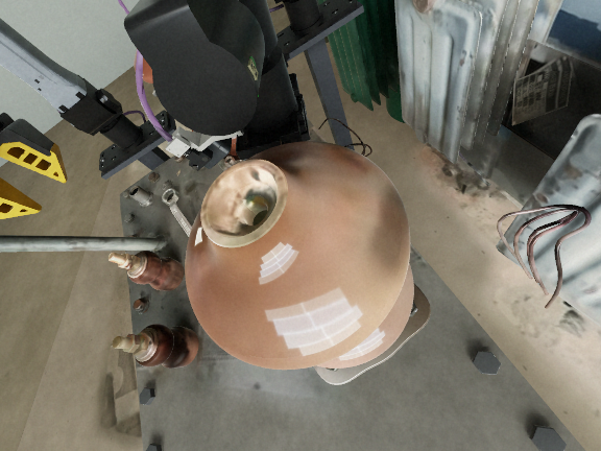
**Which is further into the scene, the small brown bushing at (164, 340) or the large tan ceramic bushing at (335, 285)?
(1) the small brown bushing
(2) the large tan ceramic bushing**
(1) the small brown bushing

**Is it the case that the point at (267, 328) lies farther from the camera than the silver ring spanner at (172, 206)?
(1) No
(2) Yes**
(1) No

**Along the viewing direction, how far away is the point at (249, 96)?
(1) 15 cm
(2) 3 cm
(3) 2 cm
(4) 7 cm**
(1) 15 cm

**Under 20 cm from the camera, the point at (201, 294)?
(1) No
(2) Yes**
(2) Yes

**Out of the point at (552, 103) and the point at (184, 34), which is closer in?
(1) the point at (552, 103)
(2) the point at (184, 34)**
(2) the point at (184, 34)

